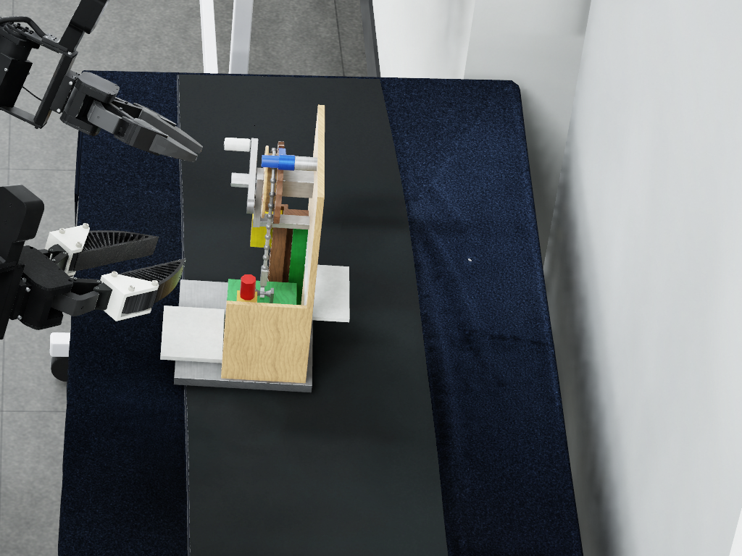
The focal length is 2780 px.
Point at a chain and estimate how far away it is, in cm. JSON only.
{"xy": [263, 278], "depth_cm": 332.5}
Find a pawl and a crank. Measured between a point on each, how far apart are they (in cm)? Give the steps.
Pawl: at (285, 164), depth: about 321.3 cm
Crank: at (246, 144), depth: about 326.8 cm
Difference in the image plane: about 5.5 cm
Depth difference = 326.8 - 321.3 = 5.5 cm
Straight-line distance = sqrt(difference in the image plane^2 + depth difference^2) = sqrt(5.5^2 + 5.5^2) = 7.8 cm
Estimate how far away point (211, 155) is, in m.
3.686
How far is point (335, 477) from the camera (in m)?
3.250
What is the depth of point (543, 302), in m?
3.523
